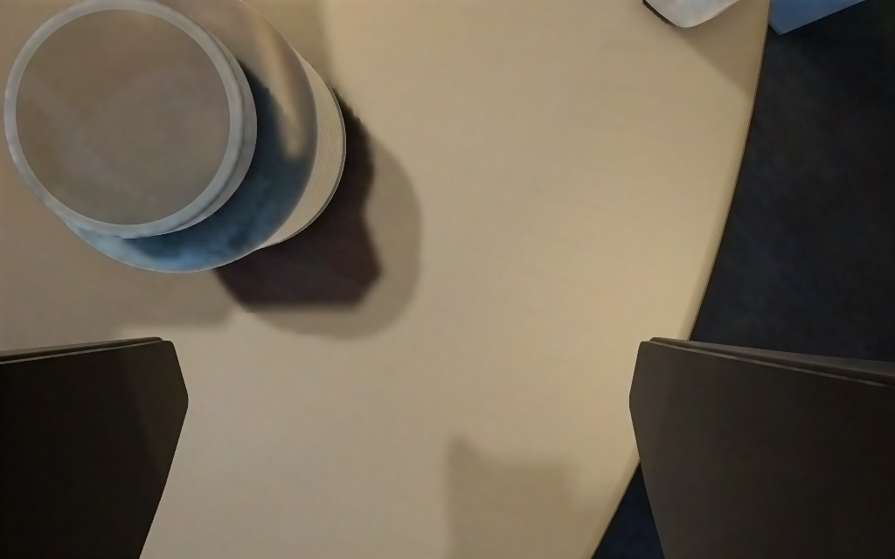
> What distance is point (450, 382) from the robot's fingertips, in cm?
13.6 centimeters
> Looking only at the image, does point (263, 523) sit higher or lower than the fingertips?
lower
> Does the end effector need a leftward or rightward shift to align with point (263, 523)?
left
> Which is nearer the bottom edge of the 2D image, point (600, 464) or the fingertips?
point (600, 464)
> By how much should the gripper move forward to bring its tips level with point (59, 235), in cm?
11.2 centimeters
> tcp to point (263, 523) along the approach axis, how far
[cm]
6.7 centimeters
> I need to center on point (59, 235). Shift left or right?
left
